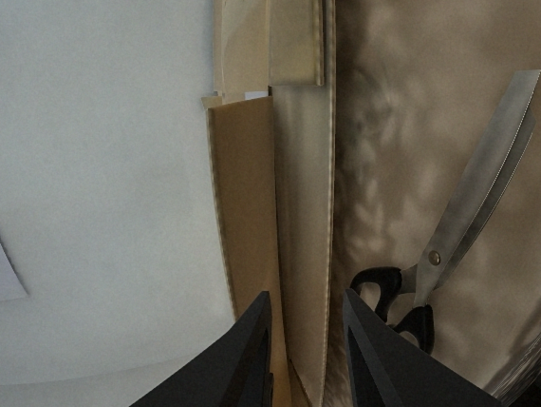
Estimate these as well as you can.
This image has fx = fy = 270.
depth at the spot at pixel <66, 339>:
51.4 cm
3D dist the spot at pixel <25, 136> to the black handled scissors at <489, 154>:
60.4 cm
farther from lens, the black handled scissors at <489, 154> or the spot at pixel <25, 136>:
the spot at pixel <25, 136>
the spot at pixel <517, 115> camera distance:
5.4 cm
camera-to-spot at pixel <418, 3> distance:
7.8 cm
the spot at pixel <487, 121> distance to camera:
6.7 cm
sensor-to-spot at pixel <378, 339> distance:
6.1 cm
